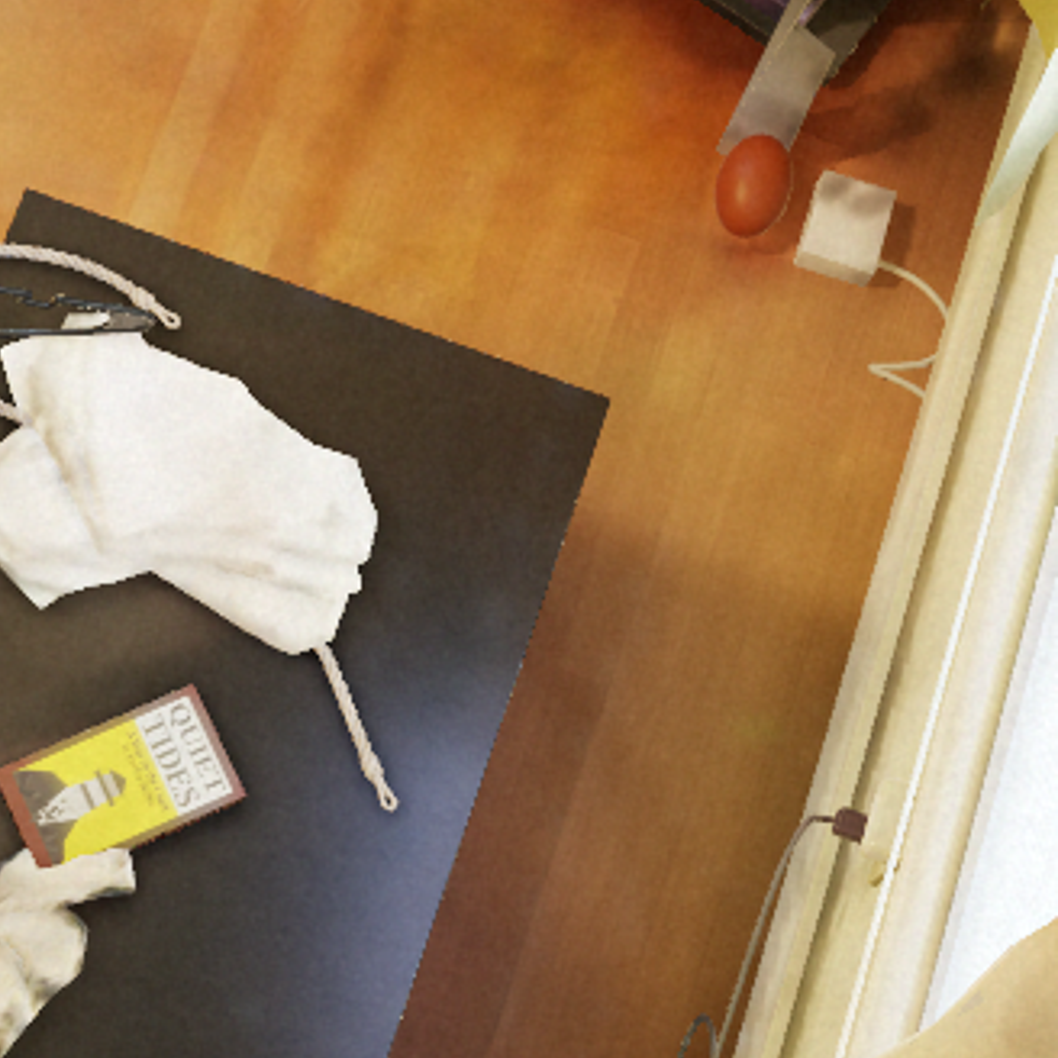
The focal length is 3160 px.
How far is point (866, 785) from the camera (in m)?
3.057
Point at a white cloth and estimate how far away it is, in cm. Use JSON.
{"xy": [79, 475], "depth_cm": 269.3}
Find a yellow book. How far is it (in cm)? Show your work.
Location: (75, 804)
Edge pixels: (16, 831), (220, 741)
Size in pixels = √((220 - 16)² + (831 - 741)²) = 223 px
True size ≈ 18.7 cm
Distance = focal length × true size / size in pixels = 3160 × 18.7 / 223 = 265.0 cm
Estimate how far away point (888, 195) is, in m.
3.352
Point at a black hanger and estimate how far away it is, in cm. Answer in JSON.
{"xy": [114, 311], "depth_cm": 255.1}
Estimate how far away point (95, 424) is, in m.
2.720
